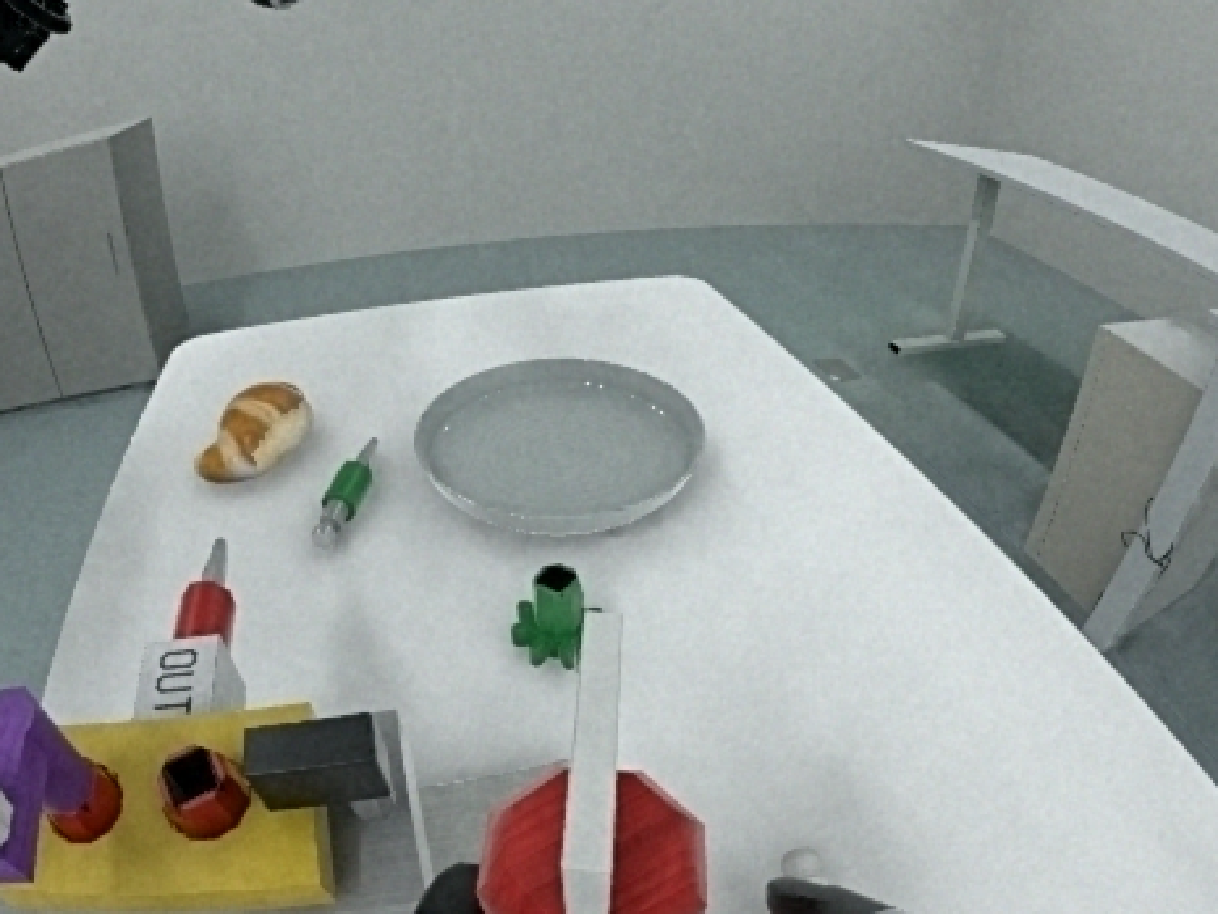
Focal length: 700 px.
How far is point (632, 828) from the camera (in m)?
0.096
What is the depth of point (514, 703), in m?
0.307
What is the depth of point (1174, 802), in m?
0.239
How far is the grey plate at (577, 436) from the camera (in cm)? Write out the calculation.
Real span ≈ 18.6 cm
Edges: (414, 446), (703, 446)
Span in the image = 703 − 414 = 289 px
Distance from the camera = focal length × real span / span in the image = 700 × 18.6 / 289 = 45.1 cm
